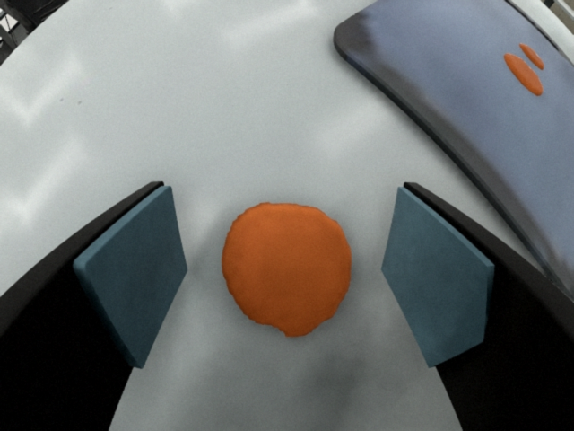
Calculate the end-effector-frame translation, excluding approach, that aligns the gripper with the point at (x=554, y=145). Use cm. Format: JSON Positive means right and down.

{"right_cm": 18.3, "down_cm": -3.7}

distance left right from fingers to the point at (x=361, y=27)? Use cm. Format: JSON Use signs: + is right.

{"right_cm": 4.3}

What's the distance between the gripper's fingertips and the point at (x=285, y=215)? Use cm. Format: JSON

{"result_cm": 1.4}

